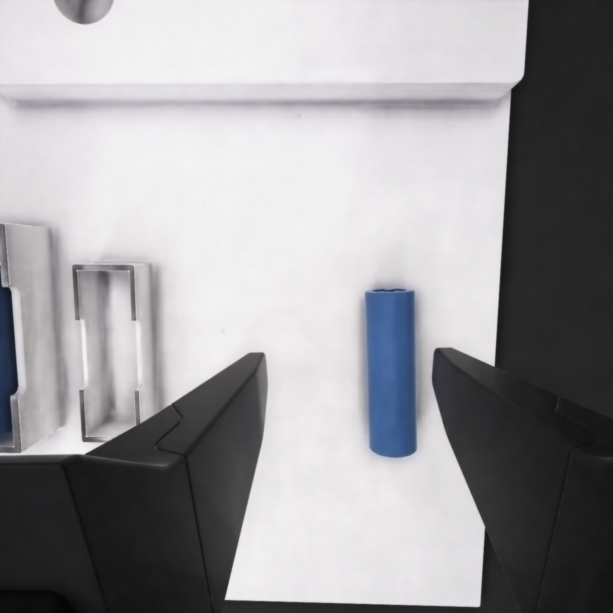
**does the spot at (293, 258) exceed 20 centimetres in distance from the camera
Answer yes or no.**
no

**does the thin blue rod at (389, 330) exceed 6 centimetres in distance from the camera
Answer yes or no.**
yes

**does the spot at (193, 80) exceed 5 centimetres in distance from the camera
Answer yes or no.**
yes

**does the spot at (308, 180) exceed 30 centimetres in distance from the camera
Answer yes or no.**
no

**does the spot at (437, 164) exceed 20 centimetres in distance from the camera
Answer yes or no.**
no

**does the spot at (436, 276) exceed 20 centimetres in distance from the camera
Answer yes or no.**
no

**From the camera, how far is the spot at (155, 282)? Report lengths in cm. Round it. Spell it out.**
fourteen centimetres

